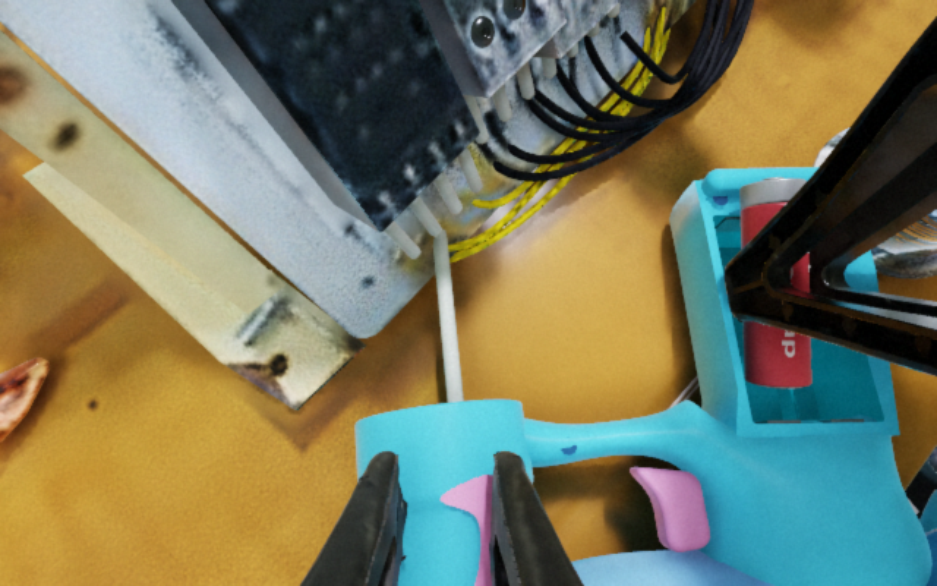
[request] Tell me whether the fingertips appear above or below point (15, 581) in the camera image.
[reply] above
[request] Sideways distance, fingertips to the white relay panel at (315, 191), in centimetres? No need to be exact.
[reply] 3 centimetres to the left
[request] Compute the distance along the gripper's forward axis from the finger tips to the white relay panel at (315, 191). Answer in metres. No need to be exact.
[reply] 0.05 metres
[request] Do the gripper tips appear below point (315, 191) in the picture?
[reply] yes
